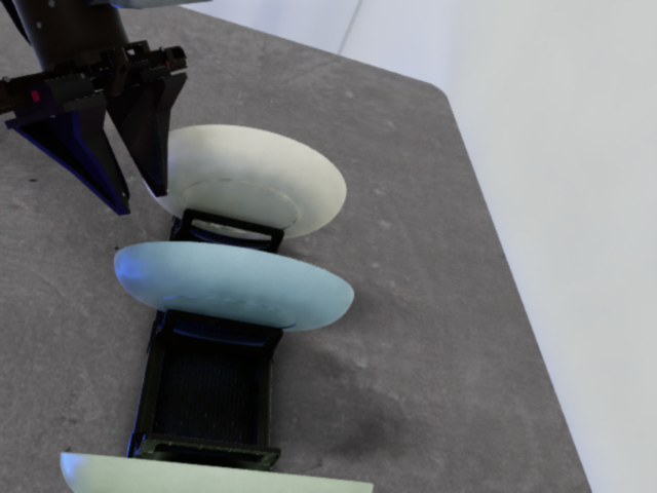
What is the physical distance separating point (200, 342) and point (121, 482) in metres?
0.248

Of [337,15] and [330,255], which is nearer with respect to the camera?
[330,255]

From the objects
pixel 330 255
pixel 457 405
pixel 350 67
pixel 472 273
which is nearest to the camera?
pixel 457 405

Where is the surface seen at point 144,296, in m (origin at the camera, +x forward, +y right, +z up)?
(0.466, -0.145, -0.039)

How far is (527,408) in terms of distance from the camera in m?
0.663

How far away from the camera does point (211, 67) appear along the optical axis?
2.915ft

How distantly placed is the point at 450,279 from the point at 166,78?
1.570 feet

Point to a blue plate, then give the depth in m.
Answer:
(288,281), 0.419 m

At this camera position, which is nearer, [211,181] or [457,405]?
[211,181]

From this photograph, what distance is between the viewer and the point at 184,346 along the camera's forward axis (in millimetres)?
549

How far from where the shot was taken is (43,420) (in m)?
0.472

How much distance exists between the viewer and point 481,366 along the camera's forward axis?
681mm

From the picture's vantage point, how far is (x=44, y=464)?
0.452m

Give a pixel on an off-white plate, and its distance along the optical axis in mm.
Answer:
(233, 163), 497 mm

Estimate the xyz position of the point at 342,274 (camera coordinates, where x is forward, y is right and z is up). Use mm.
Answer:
(698, 16, -33)

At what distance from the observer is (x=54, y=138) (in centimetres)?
37.5

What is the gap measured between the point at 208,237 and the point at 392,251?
24.5 centimetres

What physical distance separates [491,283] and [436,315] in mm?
119

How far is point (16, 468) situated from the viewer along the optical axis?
443mm
